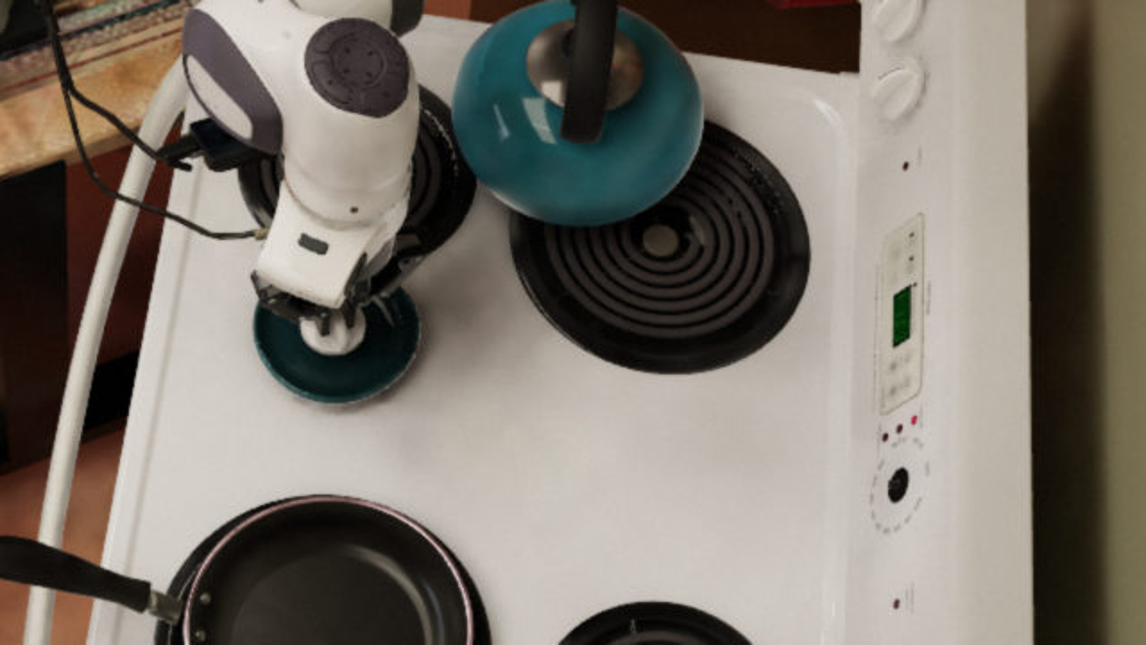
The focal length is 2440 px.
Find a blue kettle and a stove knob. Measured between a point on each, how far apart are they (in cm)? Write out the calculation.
Blue kettle: pixel (600, 147), depth ≈ 191.1 cm
Stove knob: pixel (897, 79), depth ≈ 185.7 cm
Gap in the image plane ≈ 23.1 cm
Depth gap = 191.1 − 185.7 = 5.4 cm
Total distance = √(gap in the image plane² + depth gap²) = √(23.1² + 5.4²) = 23.7 cm
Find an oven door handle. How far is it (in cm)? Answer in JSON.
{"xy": [72, 423], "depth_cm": 192.1}
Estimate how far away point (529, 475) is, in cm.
188.4
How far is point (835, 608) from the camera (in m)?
1.861
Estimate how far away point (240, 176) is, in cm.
197.1
